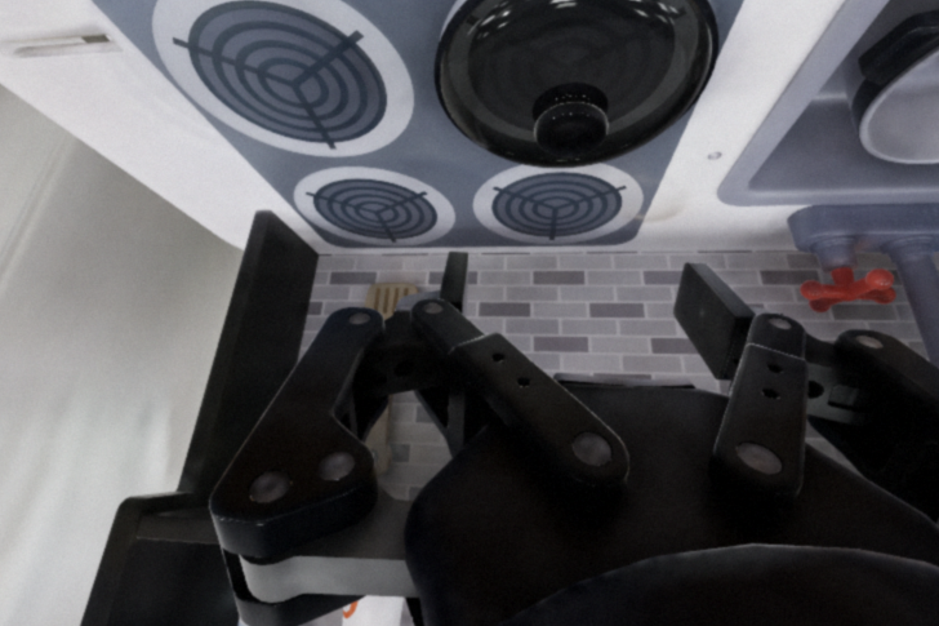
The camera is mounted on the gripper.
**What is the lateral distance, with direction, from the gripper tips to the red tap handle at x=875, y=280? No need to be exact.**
Right by 20 centimetres.

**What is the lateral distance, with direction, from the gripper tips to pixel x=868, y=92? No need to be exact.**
Right by 16 centimetres.

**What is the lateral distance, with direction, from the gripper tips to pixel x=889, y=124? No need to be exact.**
Right by 21 centimetres.

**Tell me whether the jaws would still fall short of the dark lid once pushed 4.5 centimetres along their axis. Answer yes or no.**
No.

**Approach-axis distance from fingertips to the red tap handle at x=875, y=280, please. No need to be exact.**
9 centimetres.

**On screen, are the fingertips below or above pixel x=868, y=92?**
Below.

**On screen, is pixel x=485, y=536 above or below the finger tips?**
Below.

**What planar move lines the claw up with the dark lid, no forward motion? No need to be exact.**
Right by 0 centimetres and up by 8 centimetres.

